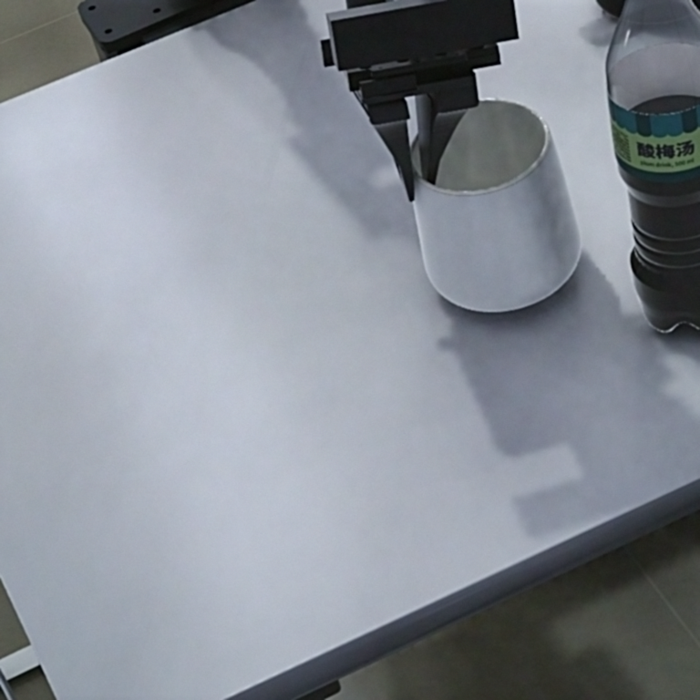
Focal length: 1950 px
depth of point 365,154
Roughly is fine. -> ~129 cm
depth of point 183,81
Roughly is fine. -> ~139 cm
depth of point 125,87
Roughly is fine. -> ~140 cm
